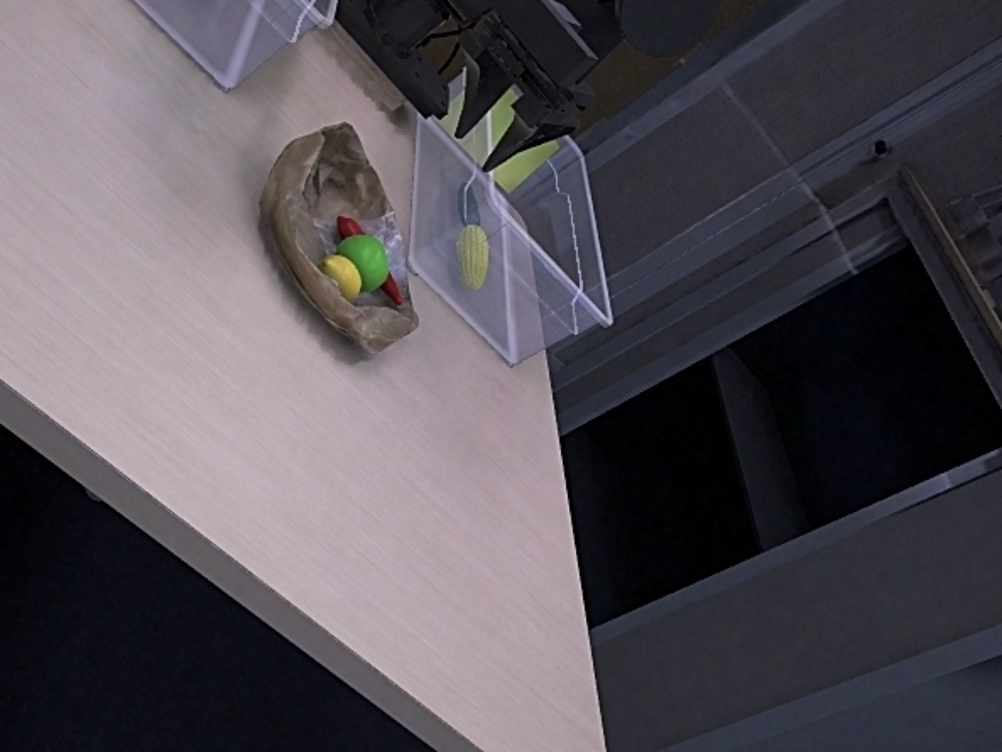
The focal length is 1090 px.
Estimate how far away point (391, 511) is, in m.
0.747
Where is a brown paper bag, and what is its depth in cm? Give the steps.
Pixel: (291, 210)
Opposite edges: (295, 138), (385, 349)
Apparent size = sqrt((385 - 295)^2 + (349 - 138)^2) = 229 px
Physical size: about 17.4 cm
Depth = focal length * physical size / apparent size = 1090 * 17.4 / 229 = 82.8 cm
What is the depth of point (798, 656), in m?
2.010
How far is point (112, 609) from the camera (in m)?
1.478
